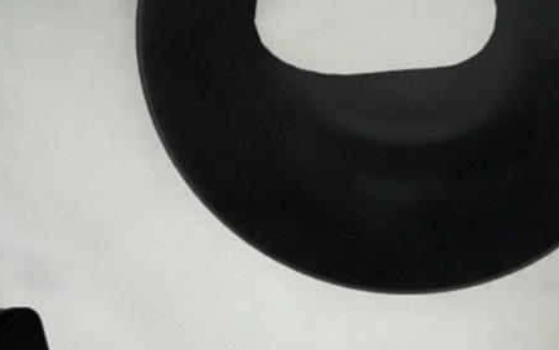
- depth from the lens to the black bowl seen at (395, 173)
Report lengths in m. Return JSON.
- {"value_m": 0.260}
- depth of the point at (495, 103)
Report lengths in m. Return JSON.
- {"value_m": 0.240}
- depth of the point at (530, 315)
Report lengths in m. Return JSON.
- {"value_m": 0.284}
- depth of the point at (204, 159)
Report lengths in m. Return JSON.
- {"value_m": 0.235}
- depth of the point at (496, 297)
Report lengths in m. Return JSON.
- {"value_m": 0.285}
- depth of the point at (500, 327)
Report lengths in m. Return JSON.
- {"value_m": 0.291}
